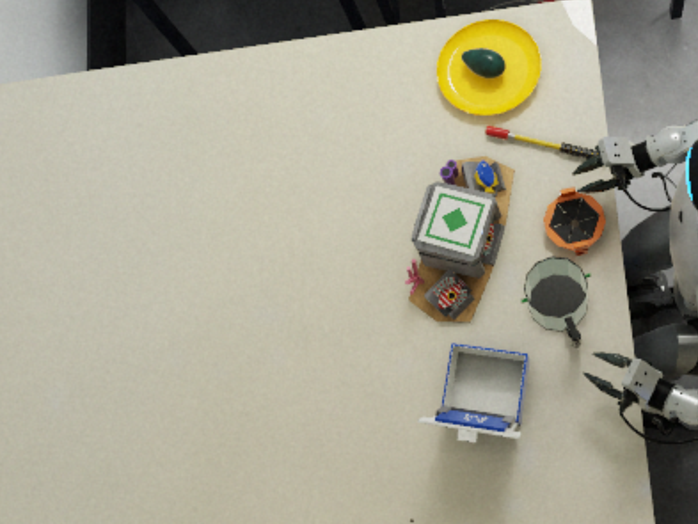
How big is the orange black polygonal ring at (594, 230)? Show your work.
Real span ≈ 11.0 cm
Edge pixels: (555, 245), (593, 197)
Apparent span = √((593 − 555)² + (245 − 197)²) = 61 px
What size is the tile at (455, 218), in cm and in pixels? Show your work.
Real span ≈ 10.2 cm
Edge pixels: (445, 248), (464, 194)
Apparent span = √((464 − 445)² + (248 − 194)²) = 57 px
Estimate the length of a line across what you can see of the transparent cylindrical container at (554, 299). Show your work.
Real span ≈ 13.3 cm
Edge pixels: (549, 330), (563, 257)
Apparent span = √((563 − 549)² + (330 − 257)²) = 74 px
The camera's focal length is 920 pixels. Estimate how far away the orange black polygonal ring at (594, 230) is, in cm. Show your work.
Depth = focal length × real span ÷ apparent span = 920 × 11.0 ÷ 61 = 165.9 cm
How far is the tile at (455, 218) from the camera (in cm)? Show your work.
Depth = focal length × real span ÷ apparent span = 920 × 10.2 ÷ 57 = 164.6 cm
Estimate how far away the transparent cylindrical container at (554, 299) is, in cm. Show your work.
Depth = focal length × real span ÷ apparent span = 920 × 13.3 ÷ 74 = 165.4 cm
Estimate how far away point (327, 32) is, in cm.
280.0
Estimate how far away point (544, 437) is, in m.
1.579
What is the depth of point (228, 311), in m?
1.760
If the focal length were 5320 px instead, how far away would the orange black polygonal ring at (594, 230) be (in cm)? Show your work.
Depth = focal length × real span ÷ apparent span = 5320 × 11.0 ÷ 61 = 959.3 cm
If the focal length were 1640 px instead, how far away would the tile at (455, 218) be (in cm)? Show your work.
Depth = focal length × real span ÷ apparent span = 1640 × 10.2 ÷ 57 = 293.5 cm
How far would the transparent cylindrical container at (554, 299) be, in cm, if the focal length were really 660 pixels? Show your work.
Depth = focal length × real span ÷ apparent span = 660 × 13.3 ÷ 74 = 118.6 cm
